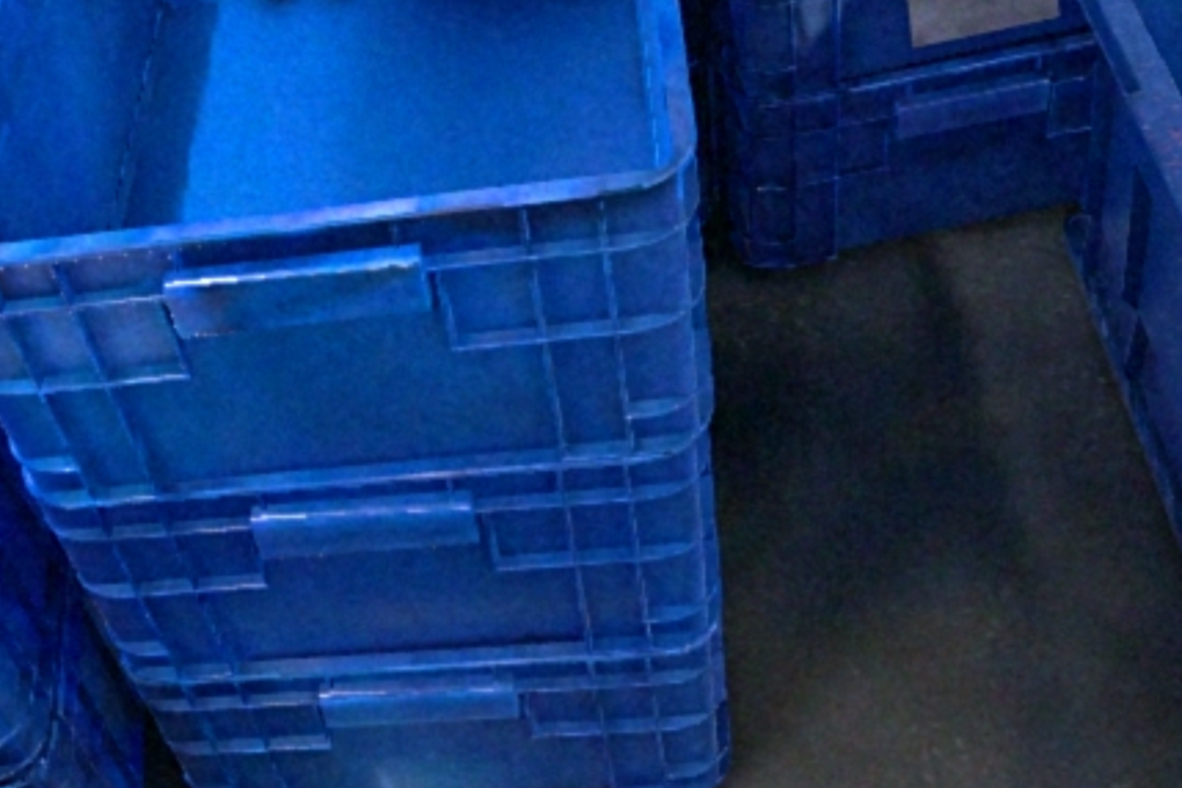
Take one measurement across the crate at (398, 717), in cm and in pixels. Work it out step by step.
Physical size ≈ 31.0 cm
Opposite edges: (171, 748), (726, 707)
Size in pixels = √((726 - 171)² + (748 - 707)²) = 557 px
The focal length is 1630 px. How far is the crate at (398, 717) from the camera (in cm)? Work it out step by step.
Distance from the camera = focal length × physical size / size in pixels = 1630 × 31.0 / 557 = 90.7 cm
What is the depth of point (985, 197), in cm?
118.7
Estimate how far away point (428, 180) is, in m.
0.875
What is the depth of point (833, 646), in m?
0.998
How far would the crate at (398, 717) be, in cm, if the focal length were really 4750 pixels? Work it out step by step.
Distance from the camera = focal length × physical size / size in pixels = 4750 × 31.0 / 557 = 264.4 cm
